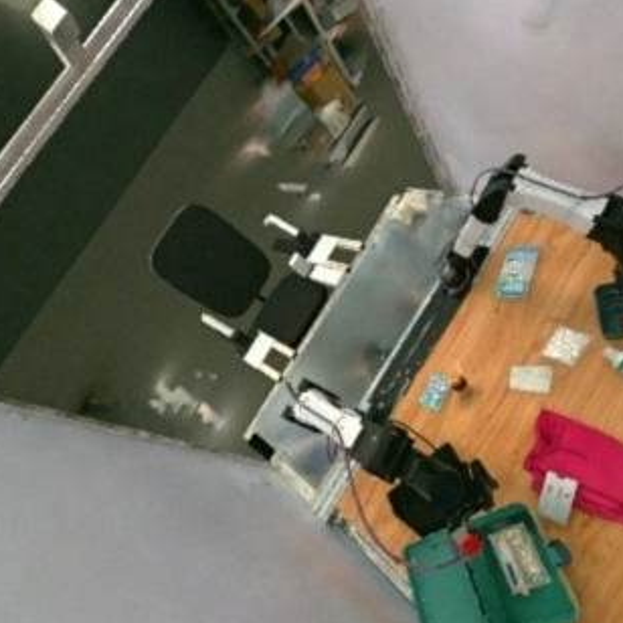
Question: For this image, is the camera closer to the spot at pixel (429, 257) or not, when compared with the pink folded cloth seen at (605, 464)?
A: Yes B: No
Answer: B

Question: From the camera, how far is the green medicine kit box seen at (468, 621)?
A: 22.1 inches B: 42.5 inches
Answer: A

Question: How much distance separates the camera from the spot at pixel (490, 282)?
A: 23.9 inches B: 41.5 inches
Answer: B

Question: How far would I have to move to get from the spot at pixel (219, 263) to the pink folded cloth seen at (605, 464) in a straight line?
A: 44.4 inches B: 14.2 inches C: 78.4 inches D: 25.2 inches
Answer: C

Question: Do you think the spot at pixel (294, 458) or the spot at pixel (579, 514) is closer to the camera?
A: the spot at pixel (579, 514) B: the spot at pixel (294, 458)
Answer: A

